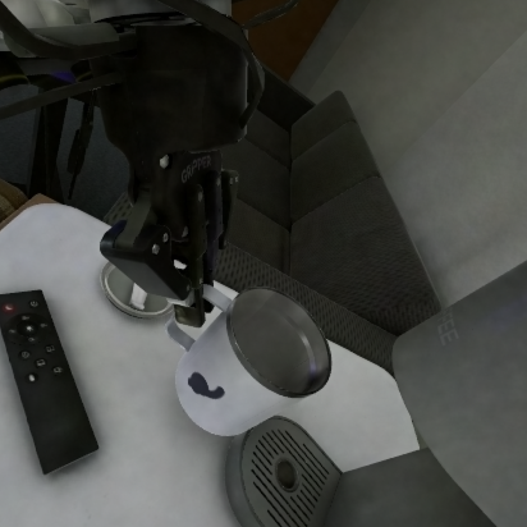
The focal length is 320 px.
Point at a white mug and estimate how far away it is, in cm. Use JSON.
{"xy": [234, 375], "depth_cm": 21.2}
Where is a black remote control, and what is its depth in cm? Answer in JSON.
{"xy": [62, 448], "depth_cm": 23.3}
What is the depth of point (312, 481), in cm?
30.7
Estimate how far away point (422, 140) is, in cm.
115.8
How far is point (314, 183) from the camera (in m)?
1.241
